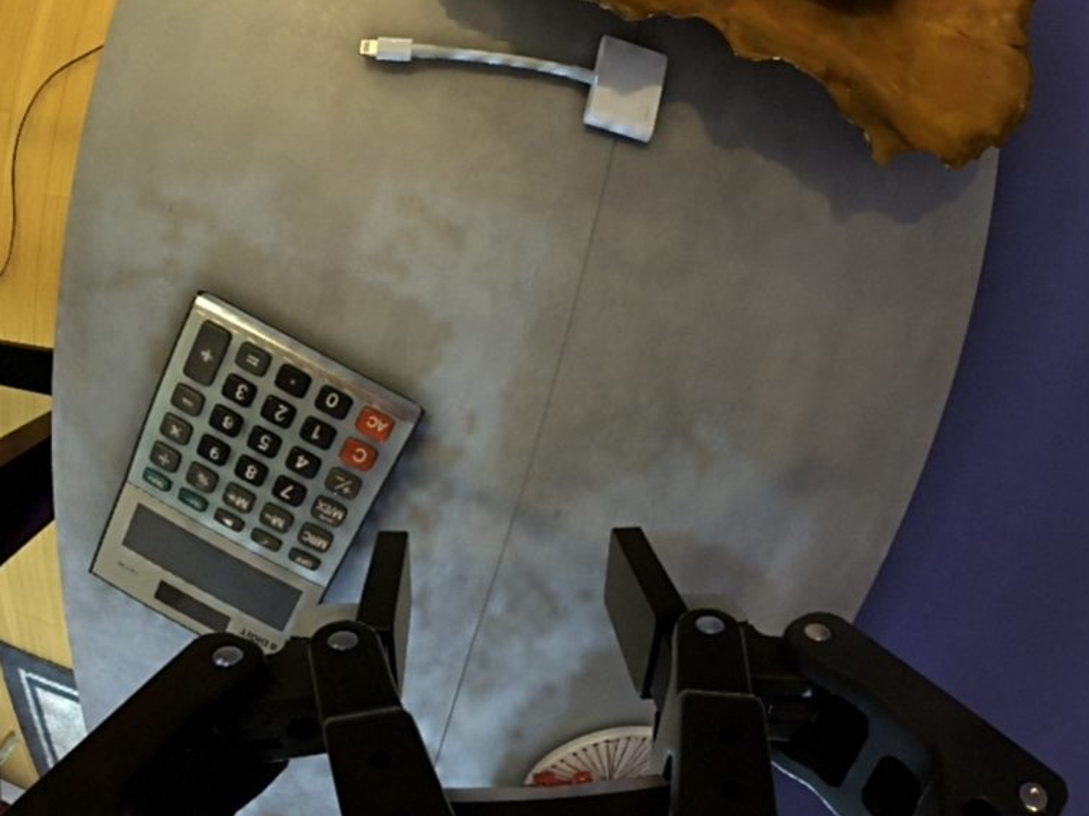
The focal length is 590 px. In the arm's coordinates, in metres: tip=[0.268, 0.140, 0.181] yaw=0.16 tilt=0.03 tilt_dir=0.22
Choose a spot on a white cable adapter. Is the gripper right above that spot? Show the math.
White cable adapter: pixel (636, 101)
Going straight down, the gripper lands at: (481, 421)
Gap right in the image ~ 0.058 m
Gap up in the image ~ 0.127 m
Image right, in the arm's axes = (cos(yaw), sin(yaw)) = (cos(0.16), sin(0.16)) = (0.987, 0.159)
Image up, in the arm's axes = (-sin(yaw), cos(yaw)) = (-0.159, 0.987)
Move = gap right * image right + gap up * image up = 0.058 * (0.987, 0.159) + 0.127 * (-0.159, 0.987) = (0.037, 0.135) m
Target = tip + move = (0.268, 0.140) + (0.037, 0.135) = (0.305, 0.275) m
Distance to move = sqrt(0.037**2 + 0.135**2) = 0.140 m
Lined up (within 0.02 m)? 0.140 >= 0.02, so no
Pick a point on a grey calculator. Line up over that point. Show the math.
Grey calculator: pixel (293, 463)
Going straight down, the gripper lands at: (481, 421)
Gap right in the image ~ -0.074 m
Gap up in the image ~ -0.012 m
Image right, in the arm's axes = (cos(yaw), sin(yaw)) = (cos(0.16), sin(0.16)) = (0.987, 0.159)
Image up, in the arm's axes = (-sin(yaw), cos(yaw)) = (-0.159, 0.987)
Move = gap right * image right + gap up * image up = -0.074 * (0.987, 0.159) + (-0.012) * (-0.159, 0.987) = (-0.071, -0.024) m
Target = tip + move = (0.268, 0.140) + (-0.071, -0.024) = (0.197, 0.116) m
Distance to move = sqrt((-0.071)**2 + (-0.024)**2) = 0.075 m
Lined up before the move (within 0.02 m)? 0.075 >= 0.02, so no
